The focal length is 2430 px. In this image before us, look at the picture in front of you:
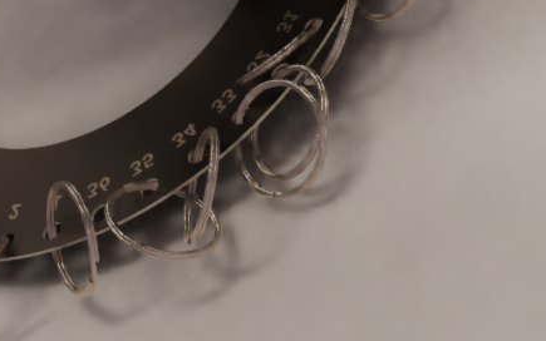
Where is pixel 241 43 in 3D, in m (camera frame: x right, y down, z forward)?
(-0.006, -0.025, 0.484)

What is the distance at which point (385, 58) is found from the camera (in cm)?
47.8

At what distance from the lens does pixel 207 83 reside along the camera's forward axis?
482 millimetres

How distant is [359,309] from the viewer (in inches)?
17.54

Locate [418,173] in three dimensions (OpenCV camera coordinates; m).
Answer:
(0.027, 0.001, 0.457)

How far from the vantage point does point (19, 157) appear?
0.50 metres

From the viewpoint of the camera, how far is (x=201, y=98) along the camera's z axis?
0.48 m

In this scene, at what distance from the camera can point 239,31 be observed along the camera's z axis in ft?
1.59

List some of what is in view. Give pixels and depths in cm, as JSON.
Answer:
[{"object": "oval ring plate", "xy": [276, 19], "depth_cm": 48.3}]

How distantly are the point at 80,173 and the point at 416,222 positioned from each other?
0.07 metres

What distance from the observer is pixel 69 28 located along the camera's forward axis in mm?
529

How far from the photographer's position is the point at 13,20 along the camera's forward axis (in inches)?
21.26
